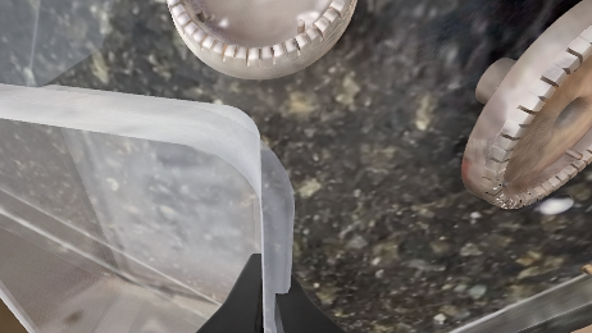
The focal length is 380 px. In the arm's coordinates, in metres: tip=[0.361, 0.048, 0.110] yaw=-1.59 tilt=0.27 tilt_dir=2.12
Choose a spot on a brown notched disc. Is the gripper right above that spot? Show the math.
Brown notched disc: pixel (519, 131)
Going straight down, the gripper lands at: (307, 109)
Offset right in the picture ≈ 0.071 m
Offset up in the picture ≈ 0.028 m (measured in the arm's xy plane; from this camera angle, the point appears below the landing spot)
Picture right, in the arm's axes = (cos(yaw), sin(yaw)) = (cos(-1.59), sin(-1.59)) = (-0.019, -1.000)
Picture up, in the arm's axes = (-sin(yaw), cos(yaw)) = (1.000, -0.019)
Move = offset right × picture right + offset up × picture up = 0.071 × (-0.019, -1.000) + 0.028 × (1.000, -0.019) = (0.027, -0.072) m
Goal = tip + move = (0.361, 0.048) + (0.027, -0.072) = (0.388, -0.024) m
Distance to move = √(0.027² + (-0.072)²) = 0.077 m
Lined up (within 0.02 m)? 0.077 ≥ 0.02, so no
